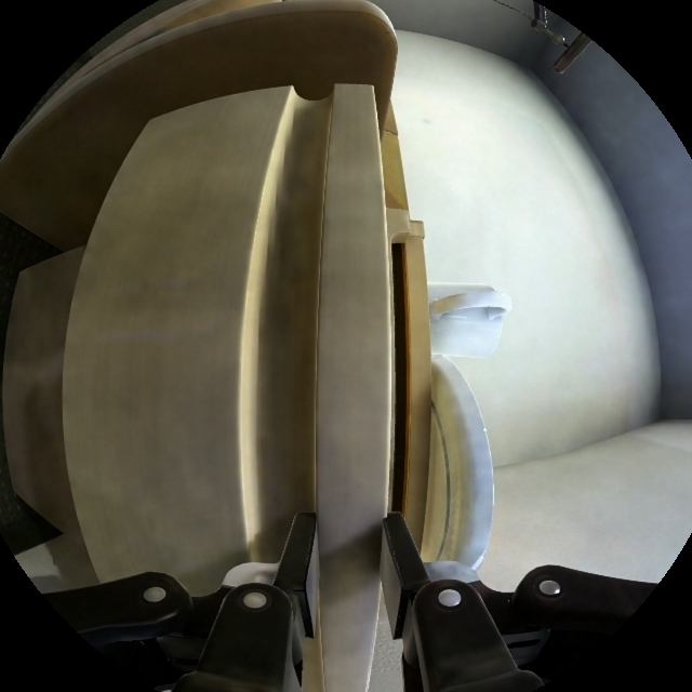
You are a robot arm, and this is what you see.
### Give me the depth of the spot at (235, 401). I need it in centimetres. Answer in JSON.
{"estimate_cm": 7.2}

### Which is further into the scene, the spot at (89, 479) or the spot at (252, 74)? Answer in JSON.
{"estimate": "spot at (252, 74)"}

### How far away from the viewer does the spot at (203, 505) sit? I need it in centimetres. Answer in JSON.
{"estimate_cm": 6.7}

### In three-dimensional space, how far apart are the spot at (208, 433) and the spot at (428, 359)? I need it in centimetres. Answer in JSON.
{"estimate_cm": 18.1}

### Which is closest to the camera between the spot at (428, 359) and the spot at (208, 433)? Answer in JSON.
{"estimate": "spot at (208, 433)"}

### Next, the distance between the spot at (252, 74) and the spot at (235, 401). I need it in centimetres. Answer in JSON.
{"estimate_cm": 24.5}

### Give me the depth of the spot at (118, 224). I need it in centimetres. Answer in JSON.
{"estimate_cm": 8.1}

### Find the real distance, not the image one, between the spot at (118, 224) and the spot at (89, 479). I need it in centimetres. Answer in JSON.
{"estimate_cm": 11.0}

